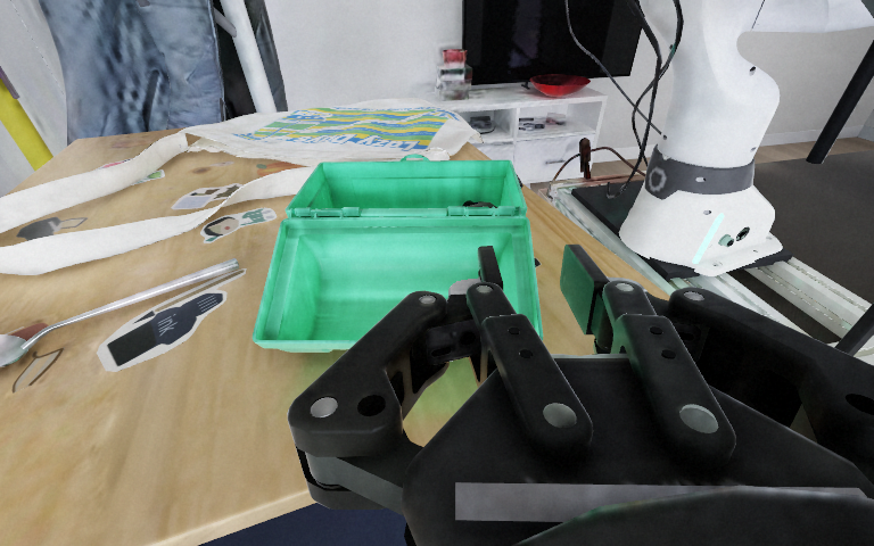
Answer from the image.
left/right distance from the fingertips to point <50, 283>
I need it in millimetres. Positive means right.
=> -316
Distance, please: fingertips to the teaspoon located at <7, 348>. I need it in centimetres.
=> 29.2
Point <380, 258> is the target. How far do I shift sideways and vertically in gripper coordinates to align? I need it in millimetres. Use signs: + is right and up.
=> [-76, -24]
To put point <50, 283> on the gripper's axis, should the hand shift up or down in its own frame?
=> down
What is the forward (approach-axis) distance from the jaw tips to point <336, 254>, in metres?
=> 0.058
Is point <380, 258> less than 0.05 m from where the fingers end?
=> Nope.
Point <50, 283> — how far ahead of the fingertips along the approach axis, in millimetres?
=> 75
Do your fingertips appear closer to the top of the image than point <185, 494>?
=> Yep.
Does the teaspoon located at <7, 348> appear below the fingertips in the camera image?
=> Yep.
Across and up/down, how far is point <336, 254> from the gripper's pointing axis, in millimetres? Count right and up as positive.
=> [-103, -21]
